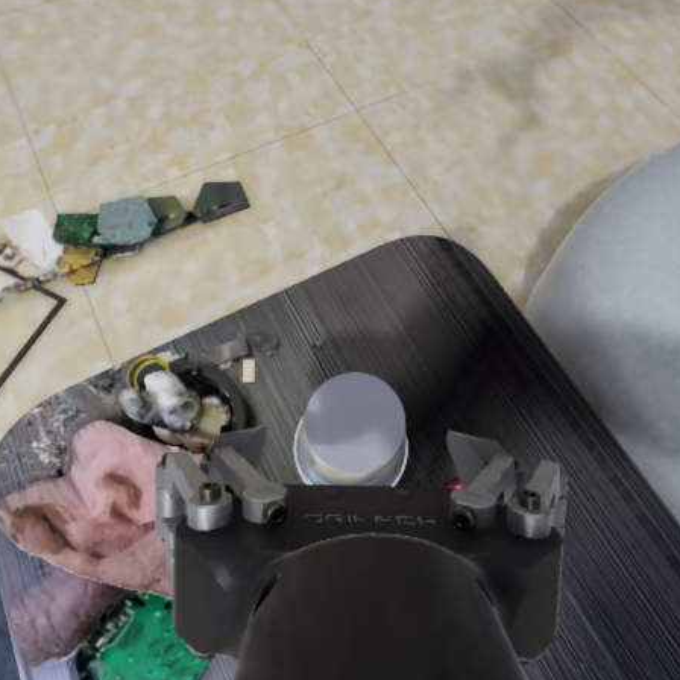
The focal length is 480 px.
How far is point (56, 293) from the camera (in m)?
0.65
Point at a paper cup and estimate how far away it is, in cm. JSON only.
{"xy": [360, 416], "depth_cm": 25.6}
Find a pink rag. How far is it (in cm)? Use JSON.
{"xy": [102, 518], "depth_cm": 27.1}
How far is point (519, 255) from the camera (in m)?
0.71
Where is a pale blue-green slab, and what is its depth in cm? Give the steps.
Pixel: (126, 220)
Endpoints: (97, 229), (154, 216)
Span in the image = √((154 - 97)² + (229 - 216)²) = 58 px
True span ≈ 8.1 cm
Depth = focal length · true span / span in the image = 480 · 8.1 / 58 = 67.0 cm
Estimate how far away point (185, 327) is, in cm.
64.1
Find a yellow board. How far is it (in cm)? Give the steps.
Pixel: (85, 260)
Endpoints: (56, 263), (99, 268)
Span in the image = √((99 - 56)² + (268 - 263)²) = 43 px
True span ≈ 6.2 cm
Depth = focal length · true span / span in the image = 480 · 6.2 / 43 = 69.2 cm
